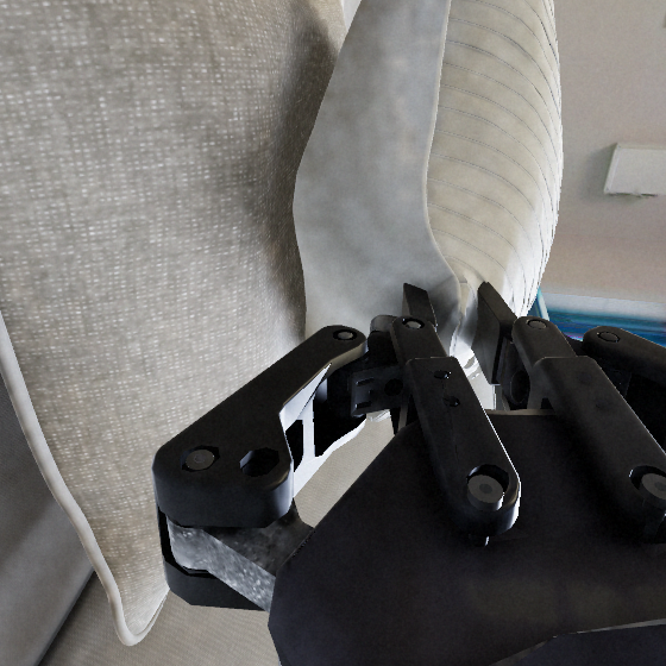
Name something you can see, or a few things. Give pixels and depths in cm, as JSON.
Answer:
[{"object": "small cream pillow", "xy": [427, 69], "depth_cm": 18.2}]

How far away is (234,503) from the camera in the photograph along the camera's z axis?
0.08 m

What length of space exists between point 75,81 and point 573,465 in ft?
0.58

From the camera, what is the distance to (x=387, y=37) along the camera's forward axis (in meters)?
0.19

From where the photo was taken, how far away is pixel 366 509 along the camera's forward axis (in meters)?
0.08

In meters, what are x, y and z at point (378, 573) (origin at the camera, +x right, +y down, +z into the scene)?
(0.007, 0.030, 0.067)

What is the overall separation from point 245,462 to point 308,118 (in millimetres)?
280

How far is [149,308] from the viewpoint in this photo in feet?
0.72

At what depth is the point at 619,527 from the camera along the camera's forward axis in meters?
0.07

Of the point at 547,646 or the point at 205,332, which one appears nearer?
the point at 547,646

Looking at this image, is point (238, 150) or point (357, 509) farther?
point (238, 150)

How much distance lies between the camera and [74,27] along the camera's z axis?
0.14 metres

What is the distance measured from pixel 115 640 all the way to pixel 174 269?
388 mm

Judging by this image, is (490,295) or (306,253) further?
(306,253)

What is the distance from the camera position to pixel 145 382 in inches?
9.78

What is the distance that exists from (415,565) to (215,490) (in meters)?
0.03

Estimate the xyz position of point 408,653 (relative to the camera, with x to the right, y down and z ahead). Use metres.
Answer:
(0.009, 0.035, 0.059)

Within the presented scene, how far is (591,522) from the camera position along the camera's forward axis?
0.237ft
